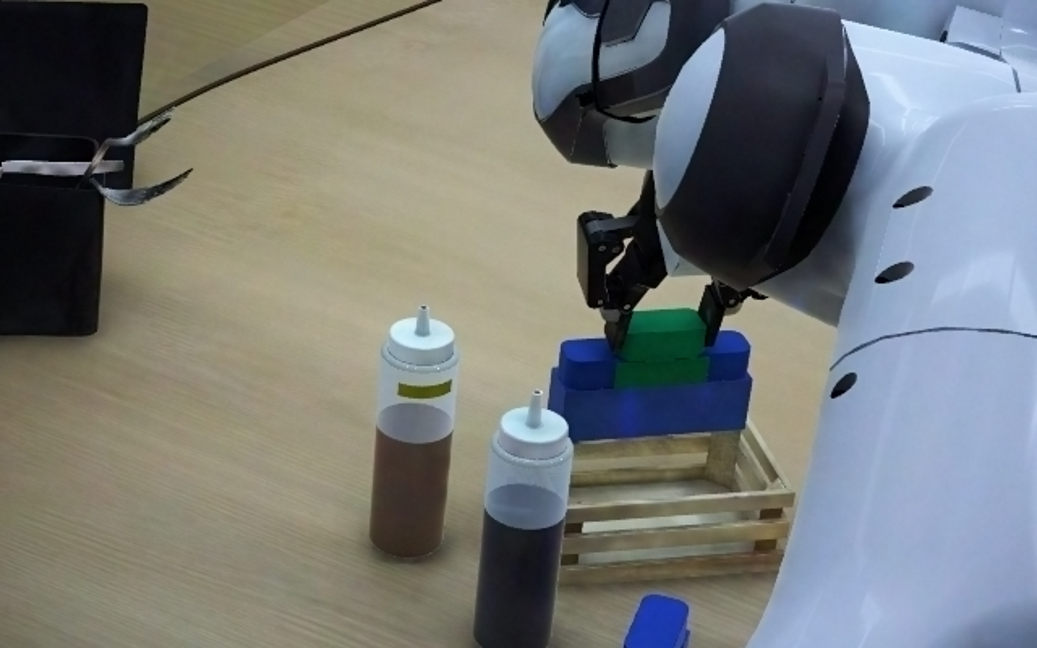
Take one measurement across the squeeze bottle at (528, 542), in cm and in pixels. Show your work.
Real size ~ 4.8 cm
Opposite edges: (481, 537), (562, 546)
Size in the image = sqrt((562 - 481)**2 + (546 - 537)**2) = 81 px
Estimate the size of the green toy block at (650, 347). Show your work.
Real size ~ 5.5 cm
Opposite edges: (620, 350), (704, 344)
Size in the image = sqrt((704 - 620)**2 + (350 - 344)**2) = 84 px
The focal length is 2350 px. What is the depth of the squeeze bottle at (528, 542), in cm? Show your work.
Distance = focal length * real size / size in the image = 2350 * 4.8 / 81 = 139.3 cm
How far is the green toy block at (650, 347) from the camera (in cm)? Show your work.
Distance = focal length * real size / size in the image = 2350 * 5.5 / 84 = 153.9 cm
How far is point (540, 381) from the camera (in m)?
1.70
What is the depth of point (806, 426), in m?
1.68
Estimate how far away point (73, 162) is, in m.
1.68
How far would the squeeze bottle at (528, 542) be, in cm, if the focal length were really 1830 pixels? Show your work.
Distance = focal length * real size / size in the image = 1830 * 4.8 / 81 = 108.4 cm
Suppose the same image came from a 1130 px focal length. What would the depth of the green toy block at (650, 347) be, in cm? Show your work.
Distance = focal length * real size / size in the image = 1130 * 5.5 / 84 = 74.0 cm
